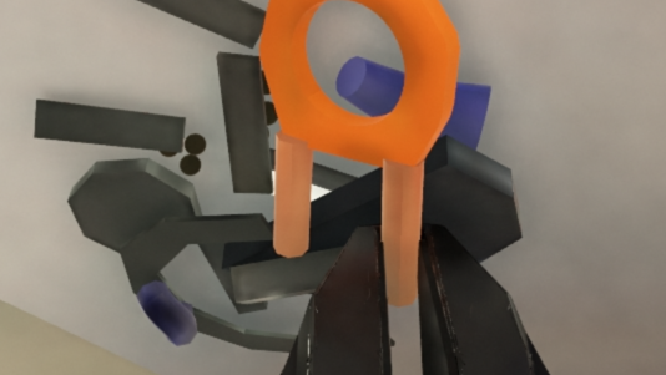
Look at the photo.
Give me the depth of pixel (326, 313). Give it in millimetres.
about 86 mm
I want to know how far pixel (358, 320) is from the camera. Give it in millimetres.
about 84 mm
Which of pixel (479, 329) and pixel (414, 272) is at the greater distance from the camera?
pixel (414, 272)
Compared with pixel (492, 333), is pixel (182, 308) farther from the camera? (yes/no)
yes
